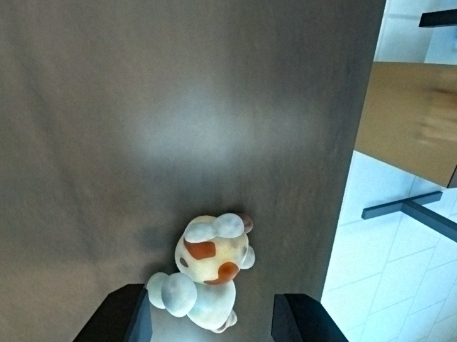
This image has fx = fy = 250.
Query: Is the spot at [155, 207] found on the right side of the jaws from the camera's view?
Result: No.
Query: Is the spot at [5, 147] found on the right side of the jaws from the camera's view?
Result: No.
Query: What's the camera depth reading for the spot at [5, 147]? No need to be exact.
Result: About 0.09 m.
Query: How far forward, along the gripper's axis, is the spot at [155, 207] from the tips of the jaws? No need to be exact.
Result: 0.03 m more.
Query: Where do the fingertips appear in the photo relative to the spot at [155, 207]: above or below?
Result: In the photo, the fingertips are below the spot at [155, 207].
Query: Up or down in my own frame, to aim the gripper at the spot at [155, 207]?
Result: You'd move up.
